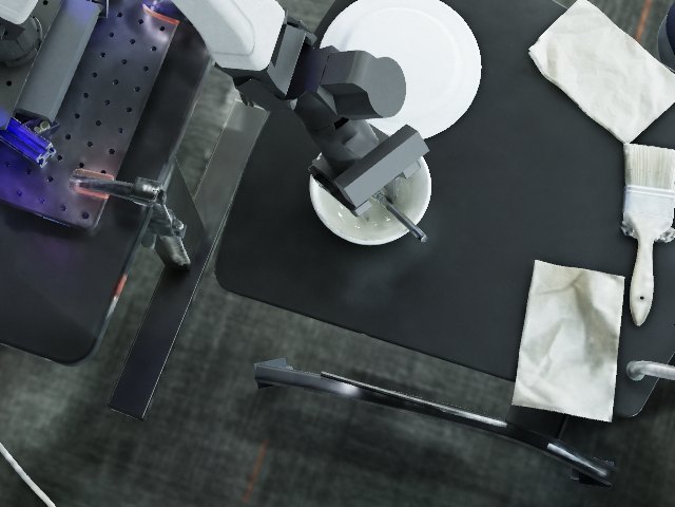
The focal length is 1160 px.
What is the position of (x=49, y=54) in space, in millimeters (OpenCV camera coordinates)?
(-312, -215, 1255)

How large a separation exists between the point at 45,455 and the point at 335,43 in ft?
3.126

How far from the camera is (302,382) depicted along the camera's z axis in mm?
1879

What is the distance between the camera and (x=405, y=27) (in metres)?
1.369

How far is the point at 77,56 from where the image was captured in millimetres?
1264

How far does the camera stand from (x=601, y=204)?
132.3cm

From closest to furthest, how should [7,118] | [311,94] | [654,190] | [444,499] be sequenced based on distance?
[311,94] < [7,118] < [654,190] < [444,499]

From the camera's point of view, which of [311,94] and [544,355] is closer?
[311,94]

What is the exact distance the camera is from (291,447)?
194.5cm

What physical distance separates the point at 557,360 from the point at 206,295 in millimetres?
886

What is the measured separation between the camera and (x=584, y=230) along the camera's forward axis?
1.315 meters

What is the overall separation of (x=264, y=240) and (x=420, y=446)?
744 mm

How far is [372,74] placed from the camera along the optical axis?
1.075 metres

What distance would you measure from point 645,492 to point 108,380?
0.919 metres

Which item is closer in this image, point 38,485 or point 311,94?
point 311,94

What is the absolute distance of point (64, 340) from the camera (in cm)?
120.7

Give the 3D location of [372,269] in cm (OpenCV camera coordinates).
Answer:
(4.0, 1.8, 130.6)
